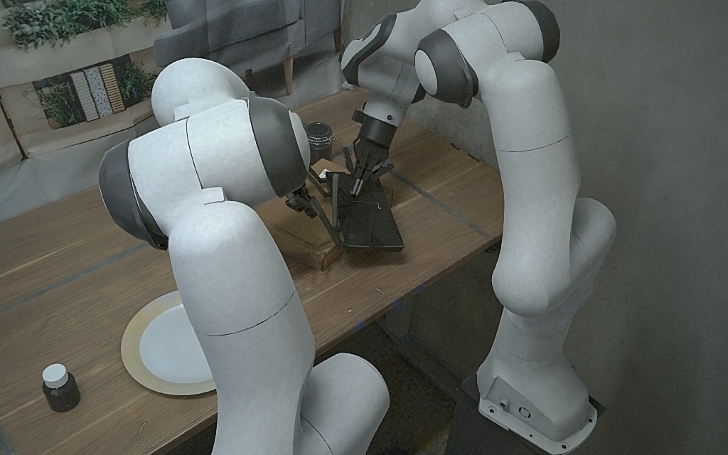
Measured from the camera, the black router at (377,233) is 1.43 m away.
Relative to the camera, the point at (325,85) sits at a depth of 2.01 m.
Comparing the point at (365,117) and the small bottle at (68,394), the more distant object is the point at (365,117).
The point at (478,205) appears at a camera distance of 1.65 m.
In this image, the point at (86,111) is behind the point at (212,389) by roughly 0.32 m.
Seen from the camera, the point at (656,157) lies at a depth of 1.40 m.
